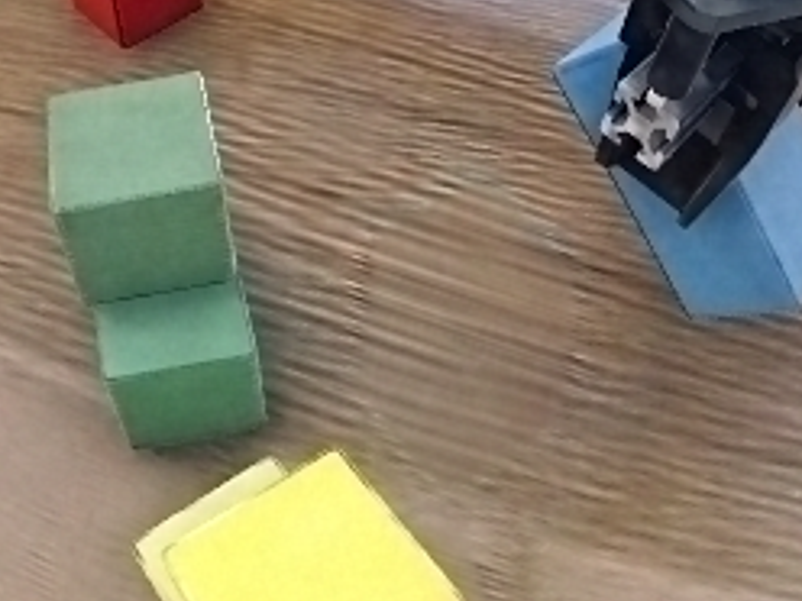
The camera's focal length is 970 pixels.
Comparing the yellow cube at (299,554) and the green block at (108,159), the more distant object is the green block.
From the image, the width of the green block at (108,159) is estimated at 30 mm.
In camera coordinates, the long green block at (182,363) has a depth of 171 mm.
